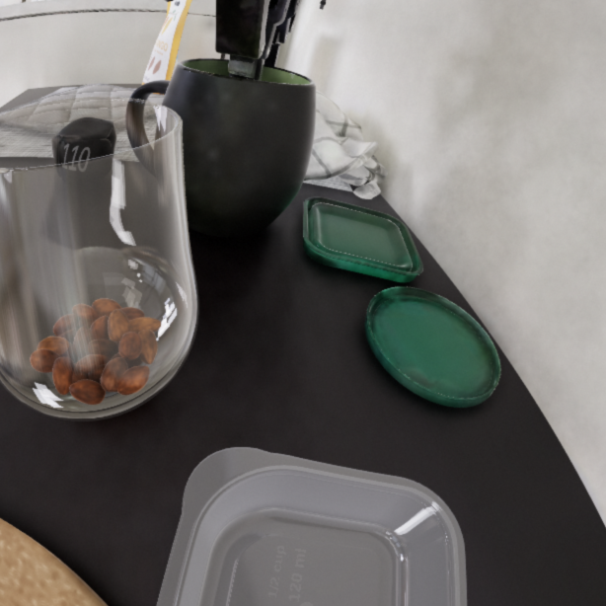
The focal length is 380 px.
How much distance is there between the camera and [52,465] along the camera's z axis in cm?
11.7

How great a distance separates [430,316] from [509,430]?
0.09 meters

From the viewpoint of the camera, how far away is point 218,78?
6.94 inches

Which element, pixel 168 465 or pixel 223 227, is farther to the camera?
pixel 223 227

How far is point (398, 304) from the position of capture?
0.24 meters

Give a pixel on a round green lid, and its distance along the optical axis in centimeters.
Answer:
[423,324], 23.1 centimeters

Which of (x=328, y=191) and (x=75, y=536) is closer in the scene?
(x=75, y=536)

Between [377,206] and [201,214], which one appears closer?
[201,214]

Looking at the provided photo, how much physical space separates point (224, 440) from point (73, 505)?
0.07 meters

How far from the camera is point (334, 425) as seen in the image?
16.4cm

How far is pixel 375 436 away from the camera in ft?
0.54

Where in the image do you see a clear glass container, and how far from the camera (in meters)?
(34, 220), 0.071 meters

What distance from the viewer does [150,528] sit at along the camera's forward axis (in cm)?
11.2

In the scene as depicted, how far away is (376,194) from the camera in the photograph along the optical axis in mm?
372

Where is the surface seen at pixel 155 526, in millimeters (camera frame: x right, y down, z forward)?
(-53, 78, 113)

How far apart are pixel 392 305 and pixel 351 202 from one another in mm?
144

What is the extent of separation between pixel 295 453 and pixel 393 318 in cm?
11.1

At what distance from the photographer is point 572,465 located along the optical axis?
17.2cm

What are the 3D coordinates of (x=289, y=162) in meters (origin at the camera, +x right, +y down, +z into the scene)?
(-0.008, -0.083, 0.217)
